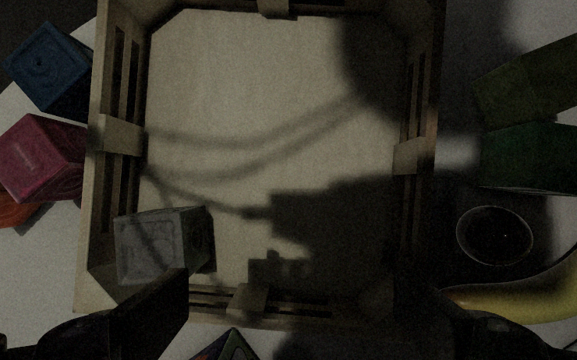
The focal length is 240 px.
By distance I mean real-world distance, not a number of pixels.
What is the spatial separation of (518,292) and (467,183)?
0.102 meters

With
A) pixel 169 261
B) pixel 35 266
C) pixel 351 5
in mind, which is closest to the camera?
pixel 169 261

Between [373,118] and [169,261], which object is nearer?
[169,261]

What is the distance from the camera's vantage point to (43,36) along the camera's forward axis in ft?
0.638

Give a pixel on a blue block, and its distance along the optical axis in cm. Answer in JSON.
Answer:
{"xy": [47, 58], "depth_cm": 19.3}

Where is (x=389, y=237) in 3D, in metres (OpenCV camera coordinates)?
(0.099, 0.056, 0.230)

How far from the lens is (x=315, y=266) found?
0.763 ft

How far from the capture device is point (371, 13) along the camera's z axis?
0.229 meters

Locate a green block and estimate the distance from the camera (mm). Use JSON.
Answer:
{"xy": [568, 171], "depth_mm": 180}

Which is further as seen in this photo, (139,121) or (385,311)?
(139,121)

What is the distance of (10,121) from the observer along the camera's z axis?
25.0cm

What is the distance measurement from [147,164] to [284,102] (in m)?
0.151

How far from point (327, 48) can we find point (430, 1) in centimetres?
8.9

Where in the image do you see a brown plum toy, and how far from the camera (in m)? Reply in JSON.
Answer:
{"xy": [498, 245], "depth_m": 0.189}

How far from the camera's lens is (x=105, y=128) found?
7.53 inches

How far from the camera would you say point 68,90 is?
0.195 m

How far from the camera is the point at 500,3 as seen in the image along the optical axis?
0.234 meters

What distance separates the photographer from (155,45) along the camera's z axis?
23.8 centimetres

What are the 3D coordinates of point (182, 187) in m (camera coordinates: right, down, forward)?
(-0.106, 0.008, 0.237)

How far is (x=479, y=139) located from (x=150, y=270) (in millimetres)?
323
